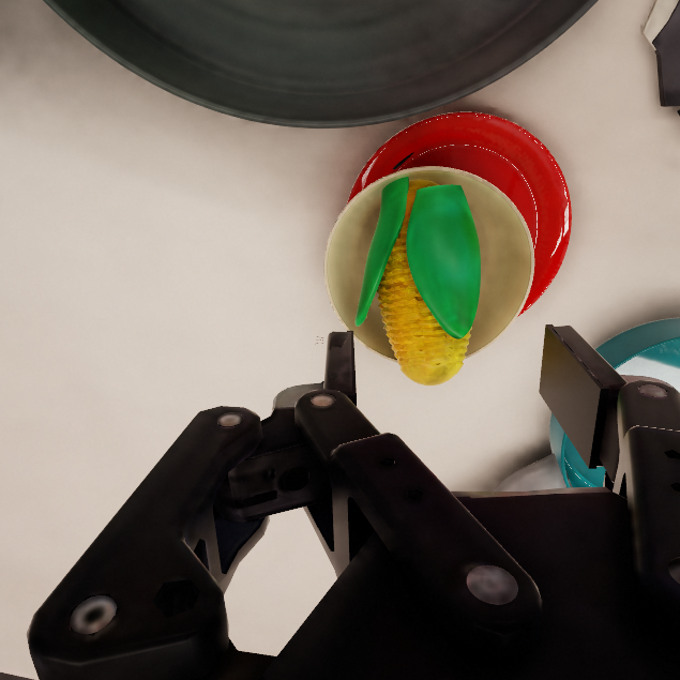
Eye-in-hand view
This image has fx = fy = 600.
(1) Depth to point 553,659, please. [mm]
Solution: About 70 mm.
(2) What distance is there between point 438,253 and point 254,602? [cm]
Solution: Straight line: 24 cm.
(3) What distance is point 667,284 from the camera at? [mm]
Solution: 274 mm from the camera.
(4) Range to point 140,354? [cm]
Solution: 29 cm or so.
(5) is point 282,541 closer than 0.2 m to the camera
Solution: no
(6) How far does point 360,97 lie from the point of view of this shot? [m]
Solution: I'd say 0.22 m.
